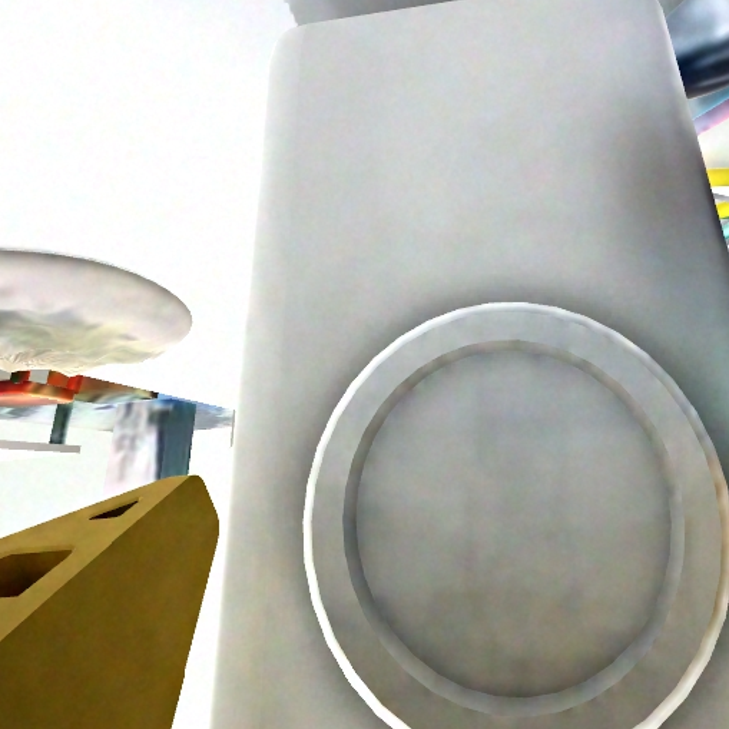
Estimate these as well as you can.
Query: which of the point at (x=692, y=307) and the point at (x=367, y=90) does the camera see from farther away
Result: point at (x=367, y=90)
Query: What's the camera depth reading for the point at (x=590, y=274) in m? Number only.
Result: 0.120
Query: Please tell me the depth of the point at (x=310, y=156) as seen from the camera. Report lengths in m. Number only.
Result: 0.153
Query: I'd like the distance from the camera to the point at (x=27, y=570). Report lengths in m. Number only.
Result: 0.087
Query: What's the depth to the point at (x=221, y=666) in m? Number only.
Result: 0.135
